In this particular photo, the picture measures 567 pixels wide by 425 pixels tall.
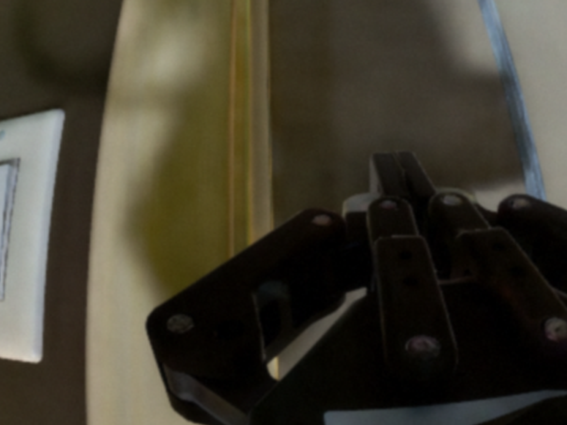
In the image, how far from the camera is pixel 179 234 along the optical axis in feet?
0.575

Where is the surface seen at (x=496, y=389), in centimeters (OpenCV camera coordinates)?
(3.5, 3.0, 7.1)

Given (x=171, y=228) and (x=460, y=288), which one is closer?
(x=460, y=288)

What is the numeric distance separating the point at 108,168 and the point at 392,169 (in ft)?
0.366

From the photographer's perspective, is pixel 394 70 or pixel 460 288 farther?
pixel 394 70

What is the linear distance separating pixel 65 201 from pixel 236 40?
104 millimetres

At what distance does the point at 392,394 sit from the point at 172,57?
6.68 inches

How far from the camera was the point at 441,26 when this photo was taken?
19.0 centimetres

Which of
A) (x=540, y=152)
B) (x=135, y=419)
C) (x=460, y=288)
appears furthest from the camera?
(x=540, y=152)

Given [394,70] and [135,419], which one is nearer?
[135,419]

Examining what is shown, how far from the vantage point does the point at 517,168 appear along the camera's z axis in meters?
0.167

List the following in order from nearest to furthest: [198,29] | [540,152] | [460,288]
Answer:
[460,288] < [540,152] < [198,29]

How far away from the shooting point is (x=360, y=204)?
0.138 metres

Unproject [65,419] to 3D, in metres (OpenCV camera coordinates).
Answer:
(-0.089, 0.087, 0.173)

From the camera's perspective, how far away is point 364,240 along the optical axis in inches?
4.75

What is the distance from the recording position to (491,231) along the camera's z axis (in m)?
0.101

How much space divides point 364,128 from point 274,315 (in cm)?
10.0

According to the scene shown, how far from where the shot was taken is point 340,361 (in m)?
0.082

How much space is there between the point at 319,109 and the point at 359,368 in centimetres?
13.2

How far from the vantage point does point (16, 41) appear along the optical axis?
0.237m

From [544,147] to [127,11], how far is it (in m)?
0.199

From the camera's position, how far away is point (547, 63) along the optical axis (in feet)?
0.614

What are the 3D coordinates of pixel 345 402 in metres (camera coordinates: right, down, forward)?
(0.010, 0.031, 0.073)
